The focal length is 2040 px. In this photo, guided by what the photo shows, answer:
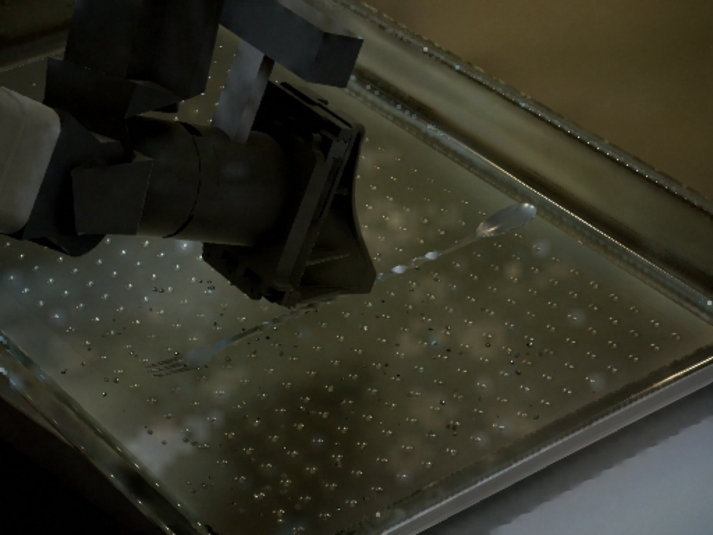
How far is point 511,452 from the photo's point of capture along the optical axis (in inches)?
37.26

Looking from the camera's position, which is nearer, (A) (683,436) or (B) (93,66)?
(B) (93,66)

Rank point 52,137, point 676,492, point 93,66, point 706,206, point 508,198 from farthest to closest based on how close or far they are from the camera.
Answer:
point 508,198 → point 706,206 → point 676,492 → point 93,66 → point 52,137

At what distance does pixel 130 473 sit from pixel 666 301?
0.344m

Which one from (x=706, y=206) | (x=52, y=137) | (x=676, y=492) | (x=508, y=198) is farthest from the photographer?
(x=508, y=198)

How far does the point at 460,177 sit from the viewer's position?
124.0cm

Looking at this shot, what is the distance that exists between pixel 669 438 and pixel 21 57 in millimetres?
560

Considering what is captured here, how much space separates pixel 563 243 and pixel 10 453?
1.429ft

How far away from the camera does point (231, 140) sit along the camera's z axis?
0.981m

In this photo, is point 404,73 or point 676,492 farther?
point 404,73

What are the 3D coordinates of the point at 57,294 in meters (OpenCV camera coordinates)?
(-0.166, 0.015, 1.132)

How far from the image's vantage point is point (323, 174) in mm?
989

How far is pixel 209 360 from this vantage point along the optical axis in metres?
1.043

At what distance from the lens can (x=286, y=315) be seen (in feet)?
3.512

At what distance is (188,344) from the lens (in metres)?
1.092

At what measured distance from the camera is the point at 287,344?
3.585 ft

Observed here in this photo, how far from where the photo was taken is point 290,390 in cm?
105.8

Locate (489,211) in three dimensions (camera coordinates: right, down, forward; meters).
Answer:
(0.079, -0.033, 1.208)

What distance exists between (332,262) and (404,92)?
278mm

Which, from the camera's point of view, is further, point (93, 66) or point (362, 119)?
point (362, 119)

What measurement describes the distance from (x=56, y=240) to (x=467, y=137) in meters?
0.448

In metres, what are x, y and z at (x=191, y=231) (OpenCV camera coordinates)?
(-0.079, -0.017, 0.973)

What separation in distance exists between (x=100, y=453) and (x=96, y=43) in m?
0.189
